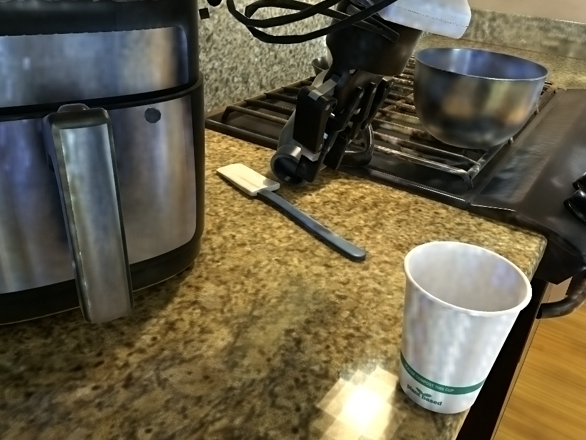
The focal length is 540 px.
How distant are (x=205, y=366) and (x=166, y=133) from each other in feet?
0.627

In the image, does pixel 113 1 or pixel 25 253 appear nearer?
pixel 113 1

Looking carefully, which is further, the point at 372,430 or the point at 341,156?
the point at 341,156

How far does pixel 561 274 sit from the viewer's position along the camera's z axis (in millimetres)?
675

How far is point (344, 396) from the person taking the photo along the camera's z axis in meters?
0.422

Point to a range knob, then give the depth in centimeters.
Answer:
[574, 203], 71.4 centimeters

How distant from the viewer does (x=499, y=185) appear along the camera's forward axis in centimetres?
75.4

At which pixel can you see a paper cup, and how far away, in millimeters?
(450, 322), 363 millimeters

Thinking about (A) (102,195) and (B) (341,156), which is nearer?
(A) (102,195)

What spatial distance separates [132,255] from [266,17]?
28.91 inches

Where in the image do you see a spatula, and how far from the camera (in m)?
(237, 176), 0.736 m

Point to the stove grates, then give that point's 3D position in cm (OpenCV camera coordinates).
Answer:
(485,153), at (29.5, -10.3, 82.5)

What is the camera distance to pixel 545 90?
1195mm

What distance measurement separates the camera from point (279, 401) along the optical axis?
16.29 inches

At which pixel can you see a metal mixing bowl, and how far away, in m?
(495,82), 0.721 m

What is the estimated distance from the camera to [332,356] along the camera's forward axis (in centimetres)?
46.0

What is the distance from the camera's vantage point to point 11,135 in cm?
36.5

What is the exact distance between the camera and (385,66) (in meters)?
0.447

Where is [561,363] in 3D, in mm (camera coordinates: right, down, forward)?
(858, 459, 1727)

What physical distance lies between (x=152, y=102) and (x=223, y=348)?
21.1 centimetres

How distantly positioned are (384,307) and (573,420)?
132.1cm

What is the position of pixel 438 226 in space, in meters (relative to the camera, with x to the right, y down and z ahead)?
(0.181, 0.008, 0.669)
